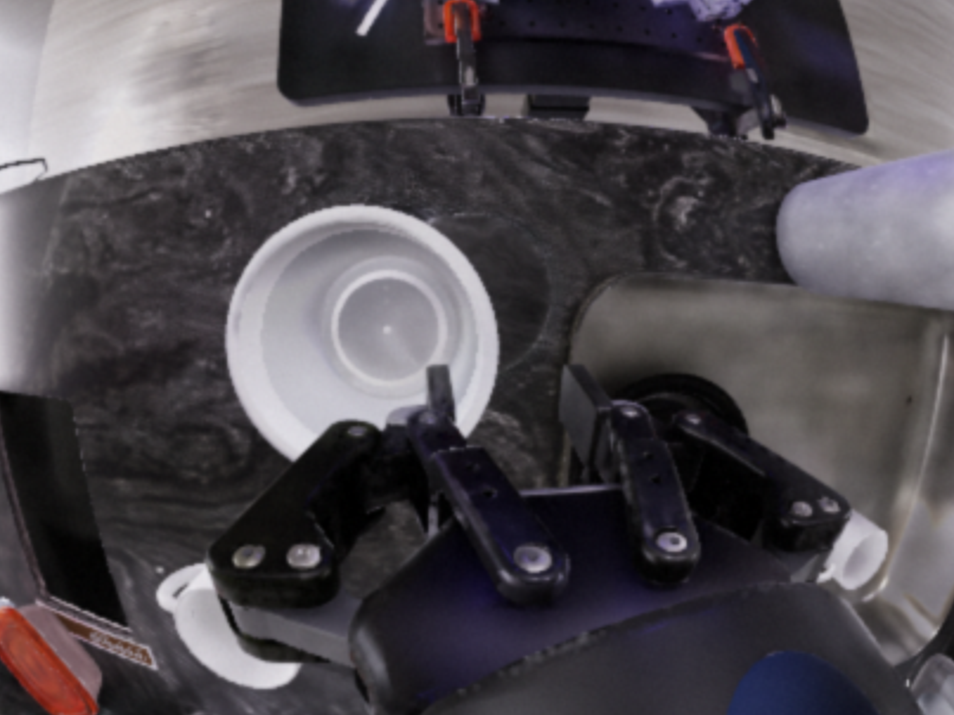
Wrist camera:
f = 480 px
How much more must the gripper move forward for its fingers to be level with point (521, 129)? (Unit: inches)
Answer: Close to 4.6 inches.
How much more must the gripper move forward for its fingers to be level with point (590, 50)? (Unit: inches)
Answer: Close to 9.8 inches.
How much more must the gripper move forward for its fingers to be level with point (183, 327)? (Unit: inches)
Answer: Close to 4.8 inches.
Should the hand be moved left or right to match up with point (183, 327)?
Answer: Hmm, left.
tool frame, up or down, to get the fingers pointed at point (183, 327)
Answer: Move down.
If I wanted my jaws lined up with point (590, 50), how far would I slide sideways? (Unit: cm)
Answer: That's 11.9 centimetres to the right.
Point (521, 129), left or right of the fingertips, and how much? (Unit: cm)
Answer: Should be 2.8 centimetres to the right.
